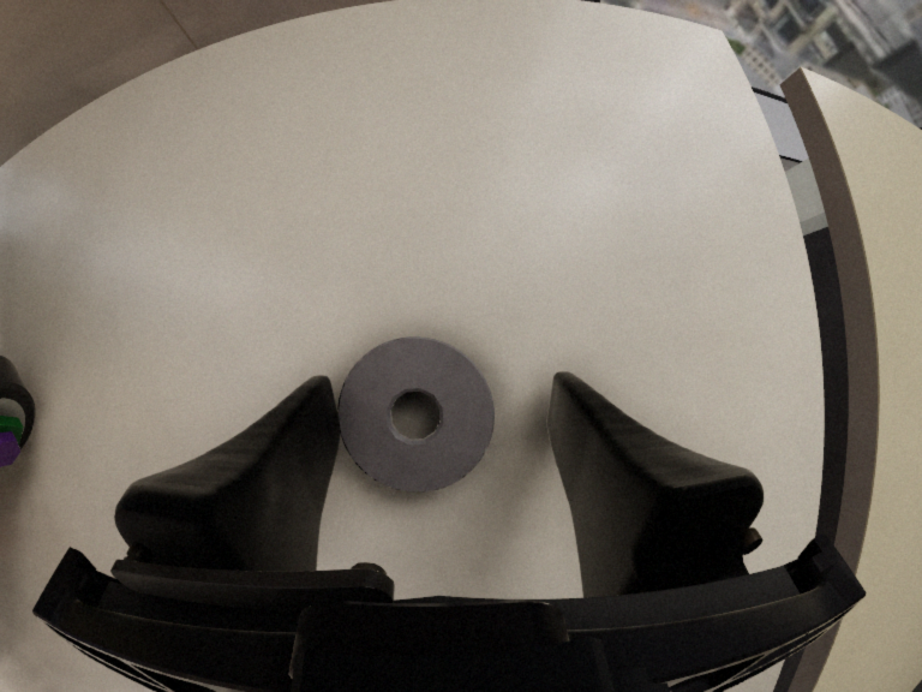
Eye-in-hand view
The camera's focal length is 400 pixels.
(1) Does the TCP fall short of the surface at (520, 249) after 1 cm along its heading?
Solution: yep
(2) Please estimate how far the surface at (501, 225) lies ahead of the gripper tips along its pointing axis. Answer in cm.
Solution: 3.5 cm
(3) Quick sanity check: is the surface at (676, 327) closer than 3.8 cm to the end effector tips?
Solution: nope
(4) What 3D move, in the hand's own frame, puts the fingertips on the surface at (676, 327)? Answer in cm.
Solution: 8.5 cm to the right / 1.5 cm up / 1.7 cm forward
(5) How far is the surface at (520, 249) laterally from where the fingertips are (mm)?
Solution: 27 mm to the right
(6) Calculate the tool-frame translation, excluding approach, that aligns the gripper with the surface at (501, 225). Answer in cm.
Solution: 2.1 cm to the right / 4.5 cm up
